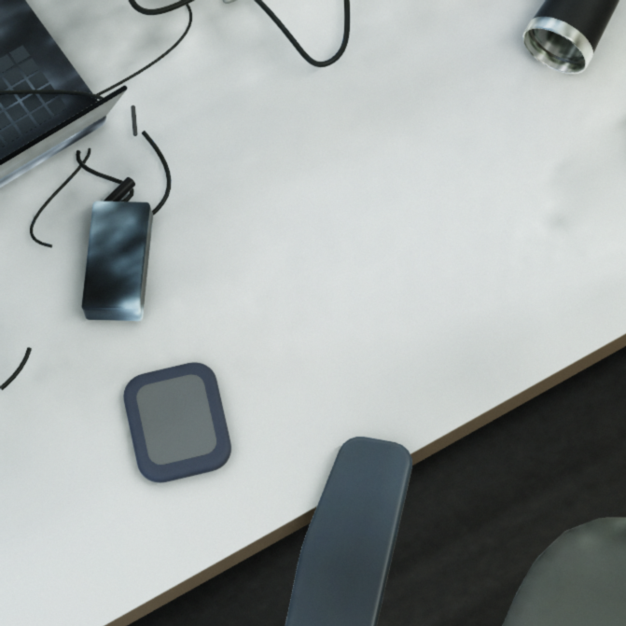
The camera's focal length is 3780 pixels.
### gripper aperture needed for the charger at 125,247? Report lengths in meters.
About 0.06 metres, judging by the image.

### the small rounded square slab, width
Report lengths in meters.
That'd be about 0.09 metres.

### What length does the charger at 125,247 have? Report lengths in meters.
0.13 metres.

